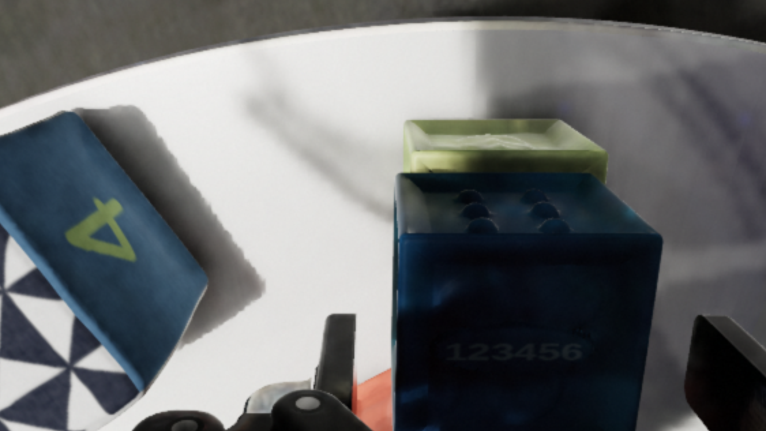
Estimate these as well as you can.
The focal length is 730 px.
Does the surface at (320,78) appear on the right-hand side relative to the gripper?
no
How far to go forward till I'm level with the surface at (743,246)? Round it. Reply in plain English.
Depth-wise, along the approach, the surface at (743,246) lies in front of the fingers by 0.09 m.
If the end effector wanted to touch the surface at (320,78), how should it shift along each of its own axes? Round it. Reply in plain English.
In gripper coordinates, the offset from the fingertips to the surface at (320,78) is 0.05 m to the left, 0.05 m up and 0.09 m forward.
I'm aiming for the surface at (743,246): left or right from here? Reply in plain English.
Relative to the gripper, the surface at (743,246) is on the right.
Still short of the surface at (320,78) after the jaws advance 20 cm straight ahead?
no
